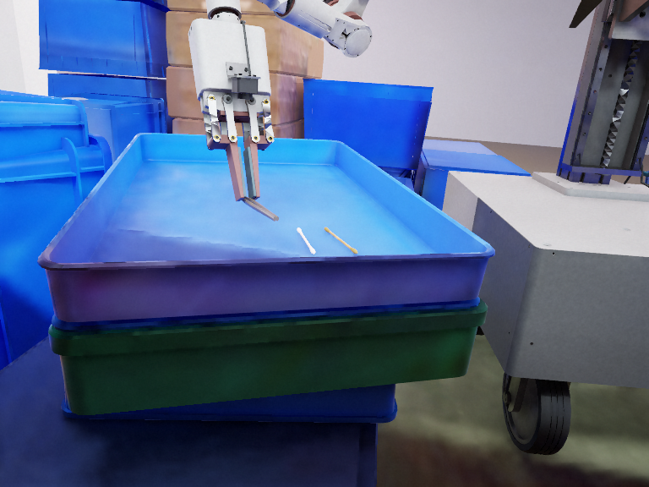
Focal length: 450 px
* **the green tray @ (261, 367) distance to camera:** 14.8 inches
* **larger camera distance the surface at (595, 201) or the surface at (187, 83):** the surface at (187, 83)
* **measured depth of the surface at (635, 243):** 24.4 inches
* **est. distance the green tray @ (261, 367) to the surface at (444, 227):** 9.6 inches
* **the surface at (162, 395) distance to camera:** 14.3 inches
